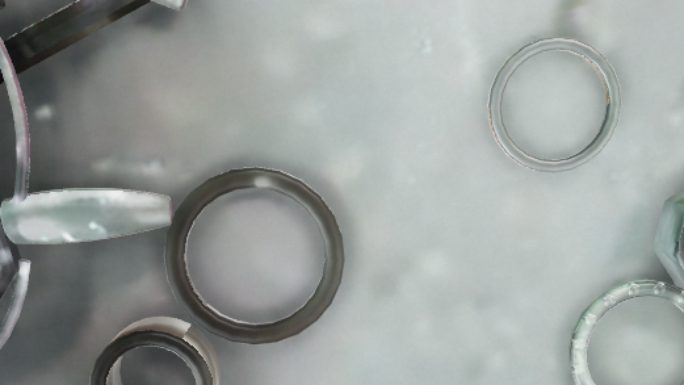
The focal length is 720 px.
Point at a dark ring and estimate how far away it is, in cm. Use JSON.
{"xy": [177, 233], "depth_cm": 17.6}
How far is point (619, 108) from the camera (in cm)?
17.6
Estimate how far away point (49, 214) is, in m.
0.160
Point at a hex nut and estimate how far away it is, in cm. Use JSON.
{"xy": [679, 239], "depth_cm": 17.3}
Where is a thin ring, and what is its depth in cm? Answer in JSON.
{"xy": [537, 163], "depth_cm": 17.8}
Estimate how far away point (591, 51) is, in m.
0.174
